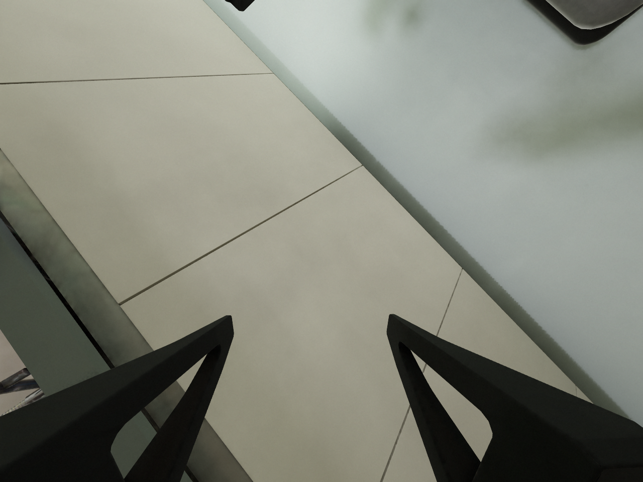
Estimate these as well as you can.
Operator: Checking: how far is pixel column 72, row 163 from my camera right now? Report lengths in centimetres.
Robot: 34.1
Operator: How far away does pixel column 74, row 267 sit from the point where this was shot? Report lengths in centimetres.
Robot: 28.6
Operator: I need the actual distance from pixel column 559, row 415 to pixel column 394, row 217, not the on-screen one. Report lengths in centimetres.
Robot: 61.9
Operator: What is the distance between the camera and pixel column 228, row 94? Report lengths in centimetres.
Robot: 57.2
Operator: Can you tell me which is farther away, pixel column 559, row 415 or pixel column 288, row 412?
Robot: pixel column 288, row 412
Operator: what is distance of pixel column 394, row 217 to the camera
Report lengths in centimetres.
Robot: 61.6
Operator: Could you estimate how far pixel column 253, row 451 is from the camera? Report lengths in centimetres.
Robot: 27.2
Operator: Measure the straight-line distance from pixel column 74, row 267 to pixel column 253, row 451. Report lengths in centimetres.
Robot: 38.7
